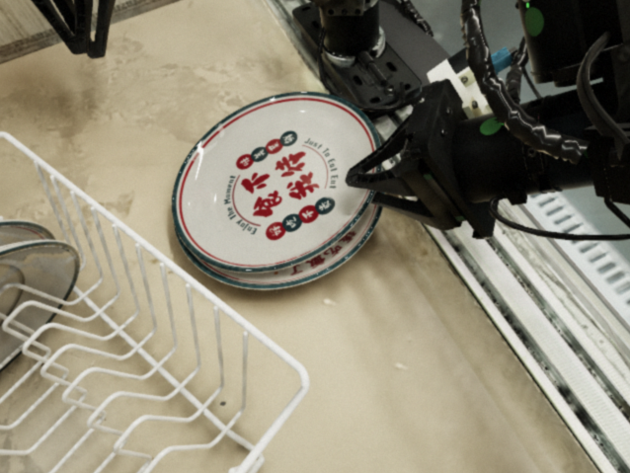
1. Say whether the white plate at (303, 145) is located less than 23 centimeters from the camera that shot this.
no
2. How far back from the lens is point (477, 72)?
20.9 centimeters or so.
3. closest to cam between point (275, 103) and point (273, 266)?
Point (273, 266) sits closer.
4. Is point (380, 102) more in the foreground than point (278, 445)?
no
